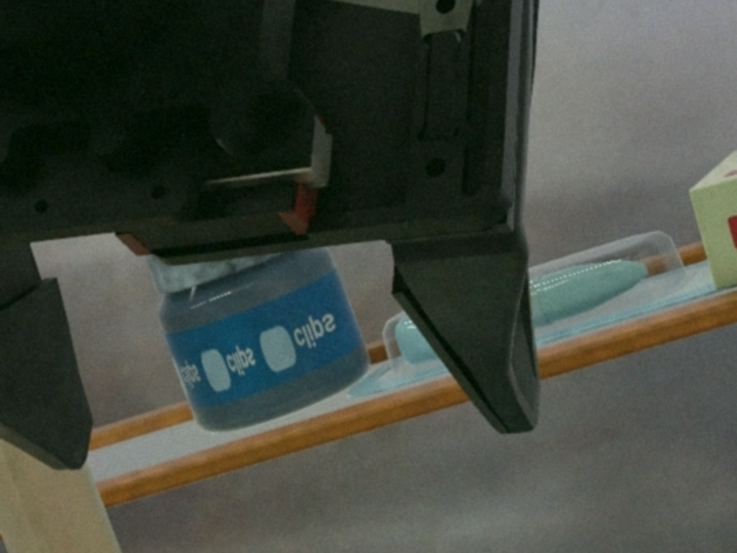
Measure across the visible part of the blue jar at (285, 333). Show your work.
Real size ~ 6.6 cm
Edge pixels: (177, 372), (352, 310)
Size in the image = sqrt((352 - 177)**2 + (372 - 310)**2) = 186 px
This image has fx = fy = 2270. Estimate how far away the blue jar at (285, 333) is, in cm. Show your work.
Depth = focal length * real size / size in the image = 2270 * 6.6 / 186 = 80.5 cm
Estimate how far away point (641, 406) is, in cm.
94.8
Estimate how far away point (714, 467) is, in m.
0.95
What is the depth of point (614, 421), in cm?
95.1
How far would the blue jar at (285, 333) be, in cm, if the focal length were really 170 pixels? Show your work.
Depth = focal length * real size / size in the image = 170 * 6.6 / 186 = 6.0 cm
